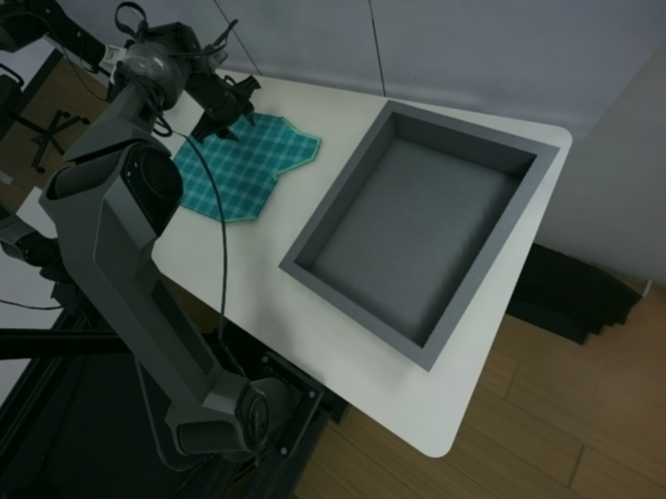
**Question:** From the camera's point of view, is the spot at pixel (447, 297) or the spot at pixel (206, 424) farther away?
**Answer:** the spot at pixel (447, 297)

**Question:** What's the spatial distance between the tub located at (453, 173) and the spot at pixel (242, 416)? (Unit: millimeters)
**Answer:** around 513 mm

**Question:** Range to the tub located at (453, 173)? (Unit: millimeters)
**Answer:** around 522 mm

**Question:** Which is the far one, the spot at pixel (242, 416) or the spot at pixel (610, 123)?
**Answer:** the spot at pixel (610, 123)

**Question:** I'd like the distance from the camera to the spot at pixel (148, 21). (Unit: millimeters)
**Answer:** around 829 mm

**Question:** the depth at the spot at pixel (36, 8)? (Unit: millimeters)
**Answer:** around 506 mm

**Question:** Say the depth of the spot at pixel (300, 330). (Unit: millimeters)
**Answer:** around 530 mm

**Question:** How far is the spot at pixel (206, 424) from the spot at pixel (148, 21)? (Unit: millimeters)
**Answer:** around 1110 mm

